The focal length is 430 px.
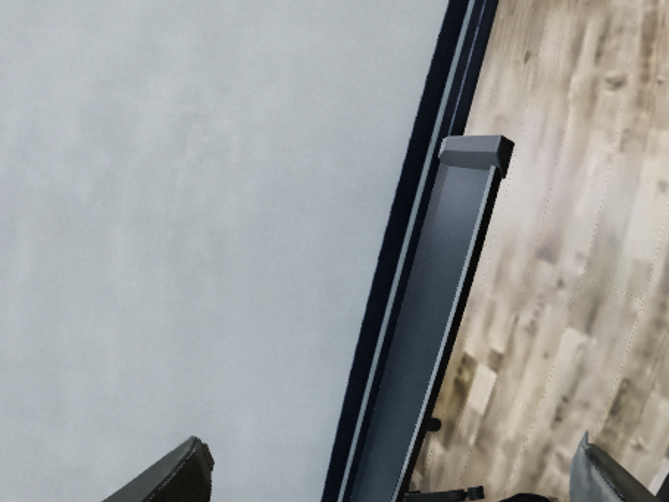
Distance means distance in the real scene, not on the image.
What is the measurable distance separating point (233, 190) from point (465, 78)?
0.094 meters

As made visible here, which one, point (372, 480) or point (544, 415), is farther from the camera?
point (544, 415)

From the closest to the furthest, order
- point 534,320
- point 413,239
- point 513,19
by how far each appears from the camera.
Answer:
point 413,239
point 534,320
point 513,19

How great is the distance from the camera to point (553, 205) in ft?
3.624

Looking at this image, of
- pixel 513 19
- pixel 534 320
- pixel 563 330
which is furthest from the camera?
pixel 513 19

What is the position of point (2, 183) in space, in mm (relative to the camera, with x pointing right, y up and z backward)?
(-115, 22, -118)

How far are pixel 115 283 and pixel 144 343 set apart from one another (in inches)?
0.95

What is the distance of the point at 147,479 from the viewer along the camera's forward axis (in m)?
0.079

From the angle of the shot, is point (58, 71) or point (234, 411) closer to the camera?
point (58, 71)

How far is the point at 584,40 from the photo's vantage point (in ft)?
3.424

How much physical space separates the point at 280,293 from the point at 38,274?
8.9 cm

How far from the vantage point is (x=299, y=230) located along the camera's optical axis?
0.151 metres

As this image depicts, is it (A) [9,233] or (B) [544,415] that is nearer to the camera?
(A) [9,233]

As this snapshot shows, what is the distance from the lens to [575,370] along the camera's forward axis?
93.3 centimetres

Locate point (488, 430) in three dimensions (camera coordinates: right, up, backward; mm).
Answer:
(460, -561, -1194)

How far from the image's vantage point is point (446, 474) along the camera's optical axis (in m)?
1.347

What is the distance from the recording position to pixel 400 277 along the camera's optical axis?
16.3cm

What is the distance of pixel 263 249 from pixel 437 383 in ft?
0.240

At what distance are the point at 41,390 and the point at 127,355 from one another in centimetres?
4.2

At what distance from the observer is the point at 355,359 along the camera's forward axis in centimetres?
16.9

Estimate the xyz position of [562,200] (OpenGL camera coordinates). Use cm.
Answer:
(62.8, 14.2, -107.4)

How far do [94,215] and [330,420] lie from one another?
0.121m

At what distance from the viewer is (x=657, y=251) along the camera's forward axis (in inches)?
29.99
